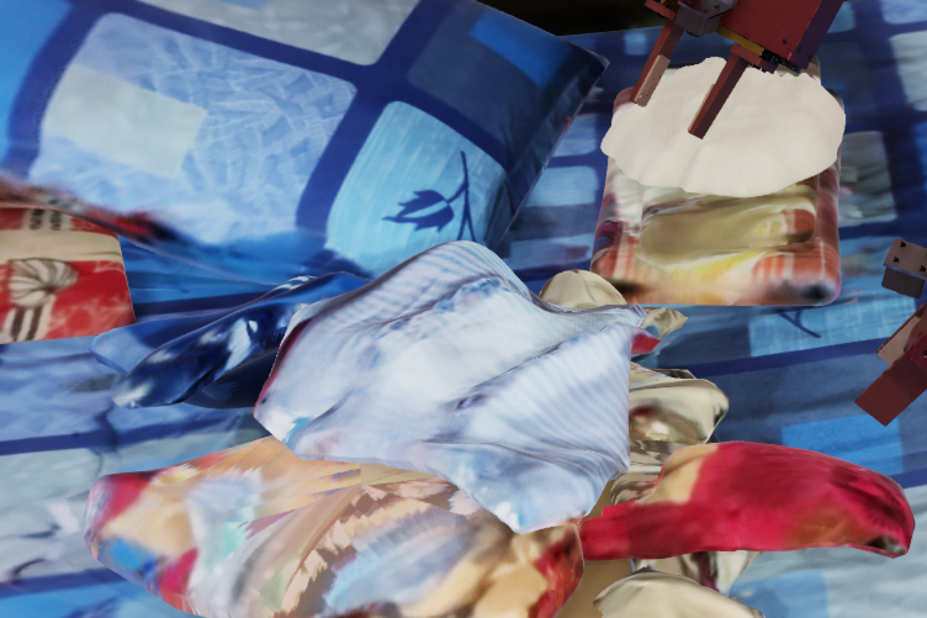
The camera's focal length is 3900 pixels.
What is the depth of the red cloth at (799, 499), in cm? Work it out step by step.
Physical size ≈ 18.1 cm
Edge pixels: (628, 501), (907, 499)
Apparent size = √((907 − 628)² + (501 − 499)²) = 279 px
Depth = focal length × physical size / apparent size = 3900 × 18.1 / 279 = 253.0 cm
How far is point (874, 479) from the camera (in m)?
2.536
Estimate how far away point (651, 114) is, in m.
3.032
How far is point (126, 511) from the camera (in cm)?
261.8
